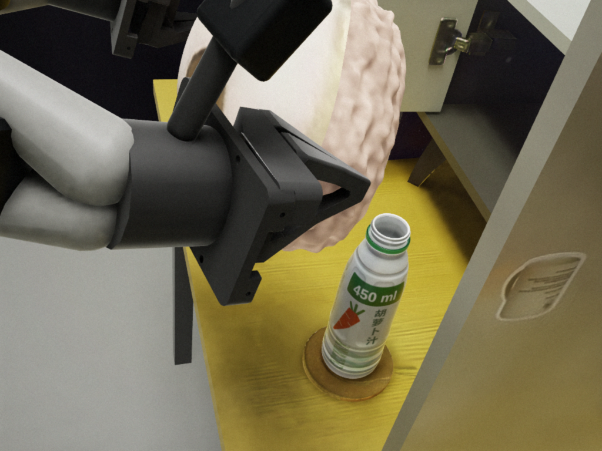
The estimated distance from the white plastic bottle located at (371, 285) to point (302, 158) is 29.9 centimeters.
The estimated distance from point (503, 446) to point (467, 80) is 54.8 centimeters.
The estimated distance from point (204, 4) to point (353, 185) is 12.8 centimeters.
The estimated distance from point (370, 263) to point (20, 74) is 37.3 centimeters.
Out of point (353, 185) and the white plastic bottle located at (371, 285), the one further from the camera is the white plastic bottle located at (371, 285).
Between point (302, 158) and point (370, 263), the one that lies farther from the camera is point (370, 263).
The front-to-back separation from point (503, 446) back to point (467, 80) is 41.5 centimeters.
